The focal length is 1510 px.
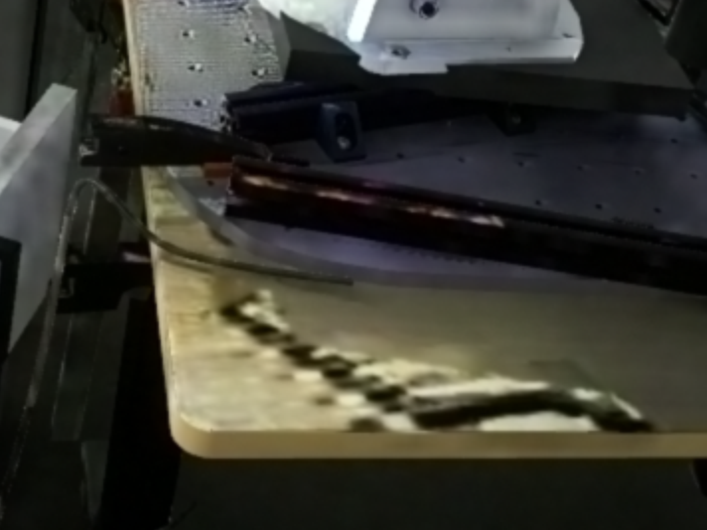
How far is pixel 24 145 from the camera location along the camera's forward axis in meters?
0.90

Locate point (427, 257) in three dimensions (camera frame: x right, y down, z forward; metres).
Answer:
(0.042, -0.005, 0.853)

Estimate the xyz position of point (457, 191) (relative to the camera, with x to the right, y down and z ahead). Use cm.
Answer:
(6.3, -4.4, 90.9)

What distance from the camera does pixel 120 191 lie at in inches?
34.18

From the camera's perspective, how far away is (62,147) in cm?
96.2

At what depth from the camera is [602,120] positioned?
1.01m

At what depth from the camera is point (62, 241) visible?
2.785 feet

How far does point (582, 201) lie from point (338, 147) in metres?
0.16

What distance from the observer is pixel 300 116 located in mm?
901

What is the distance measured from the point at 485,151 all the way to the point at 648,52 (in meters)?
0.15

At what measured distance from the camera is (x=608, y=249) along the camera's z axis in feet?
2.79

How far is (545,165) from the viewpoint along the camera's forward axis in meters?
0.95

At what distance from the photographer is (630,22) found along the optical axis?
3.390ft

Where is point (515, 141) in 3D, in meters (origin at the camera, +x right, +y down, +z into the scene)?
(0.104, -0.079, 0.965)
